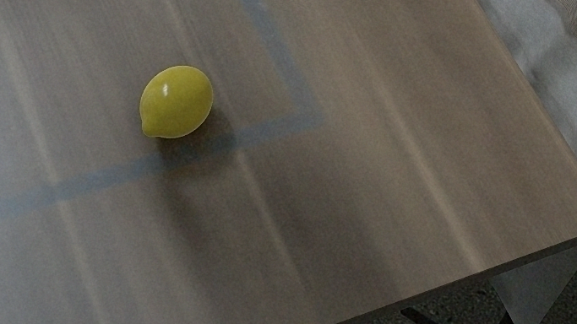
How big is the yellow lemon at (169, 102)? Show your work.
True size ≈ 6.8 cm
Opposite edges: (140, 102), (212, 102)
Size in pixels = 212 - 140 = 72 px
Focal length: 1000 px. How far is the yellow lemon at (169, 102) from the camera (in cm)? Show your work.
Depth = focal length × true size / size in pixels = 1000 × 6.8 / 72 = 94.4 cm
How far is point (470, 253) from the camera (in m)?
0.971
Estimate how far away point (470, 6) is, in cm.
114.1
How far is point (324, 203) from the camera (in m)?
0.971
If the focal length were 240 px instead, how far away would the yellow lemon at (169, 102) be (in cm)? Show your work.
Depth = focal length × true size / size in pixels = 240 × 6.8 / 72 = 22.7 cm
